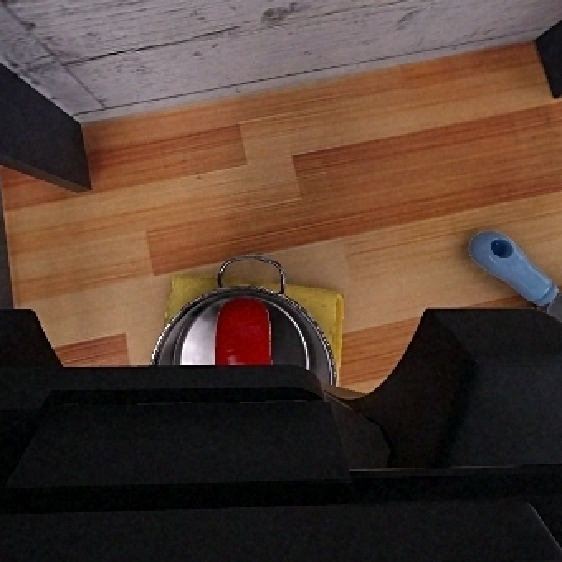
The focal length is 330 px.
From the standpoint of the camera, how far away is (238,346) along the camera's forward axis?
0.602ft

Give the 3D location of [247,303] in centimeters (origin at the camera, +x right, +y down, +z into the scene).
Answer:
(-2.5, 0.7, 19.4)

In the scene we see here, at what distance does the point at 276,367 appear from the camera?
40 millimetres

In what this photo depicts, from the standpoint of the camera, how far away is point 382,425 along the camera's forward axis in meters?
0.074

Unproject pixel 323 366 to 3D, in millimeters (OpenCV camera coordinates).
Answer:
(17, 40, 204)

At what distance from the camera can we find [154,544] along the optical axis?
2.7 cm

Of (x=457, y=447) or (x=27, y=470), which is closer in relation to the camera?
(x=27, y=470)

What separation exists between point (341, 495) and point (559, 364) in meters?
0.034

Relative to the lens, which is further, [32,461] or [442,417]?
[442,417]

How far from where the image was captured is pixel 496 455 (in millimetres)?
58

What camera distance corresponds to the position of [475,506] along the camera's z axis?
0.032 meters

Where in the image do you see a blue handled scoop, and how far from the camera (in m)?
[544, 295], 0.223 m

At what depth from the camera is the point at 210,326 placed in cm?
21.0

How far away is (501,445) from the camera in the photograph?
0.186 feet

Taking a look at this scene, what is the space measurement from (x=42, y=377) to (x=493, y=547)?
42mm
